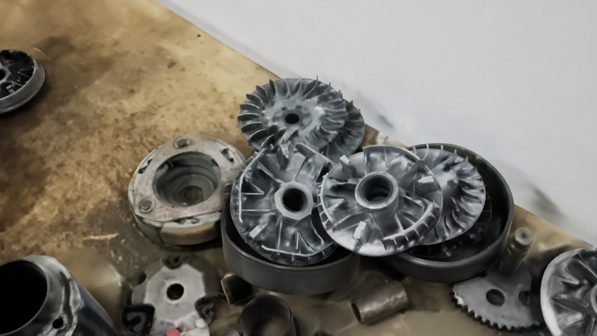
In this image, the depth of the silver variator at <251, 199> is roughly 0.486m.
The camera is separated from the metal bushing at <373, 300> by 0.449m.
The worn clutch assembly at <167, 208> appears at a camera distance of 0.508m.
From the camera's viewpoint, the closer of the fan pulley at <318, 123> and the dull ramp plate at <150, 310> is the dull ramp plate.
The Euclidean distance from the silver variator at <251, 199> to the worn clutch assembly at <167, 208> measures 0.086m.
The grey kick starter gear at <516, 314> lies at roughly 0.447m from the camera.
The actual distance between the metal bushing at <373, 300> and point <244, 176> is close to 0.159m.
Point <274, 307> lies at roughly 0.450m from the camera.
